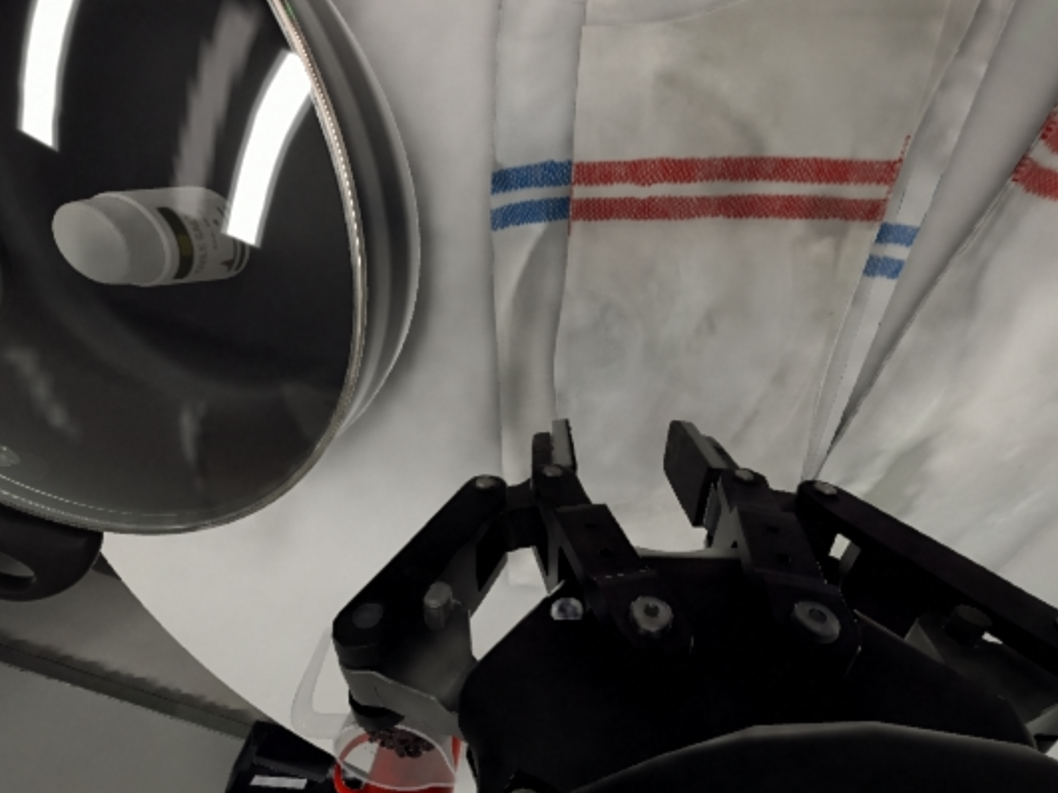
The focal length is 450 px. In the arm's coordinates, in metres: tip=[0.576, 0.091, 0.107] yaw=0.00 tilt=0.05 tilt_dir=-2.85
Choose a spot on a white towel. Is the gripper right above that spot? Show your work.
White towel: pixel (556, 2)
Going straight down, the gripper lands at: (598, 368)
Offset right in the image: about -0.029 m
Offset up in the image: about 0.152 m
Image right, in the arm's axes = (cos(yaw), sin(yaw)) = (cos(0.00), sin(0.00)) = (1.000, 0.000)
Image up, in the arm's axes = (-sin(yaw), cos(yaw)) = (0.000, 1.000)
Move = offset right * image right + offset up * image up = -0.029 * (1.000, 0.000) + 0.152 * (0.000, 1.000) = (-0.029, 0.152) m
Target = tip + move = (0.576, 0.091) + (-0.029, 0.152) = (0.547, 0.243) m
Distance to move = sqrt((-0.029)^2 + 0.152^2) = 0.155 m
Lined up (within 0.02 m)? 0.155 >= 0.02, so no
